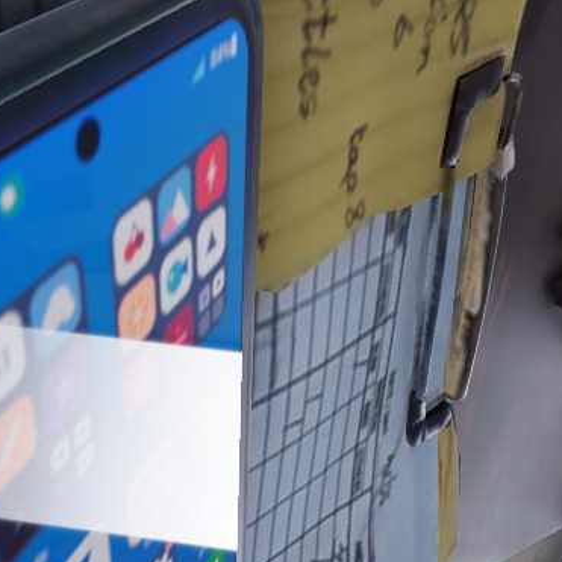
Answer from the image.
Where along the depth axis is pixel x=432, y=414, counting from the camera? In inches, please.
9.0 in.
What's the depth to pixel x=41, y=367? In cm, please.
8.2 cm.
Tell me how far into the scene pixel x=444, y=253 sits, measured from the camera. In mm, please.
196 mm.
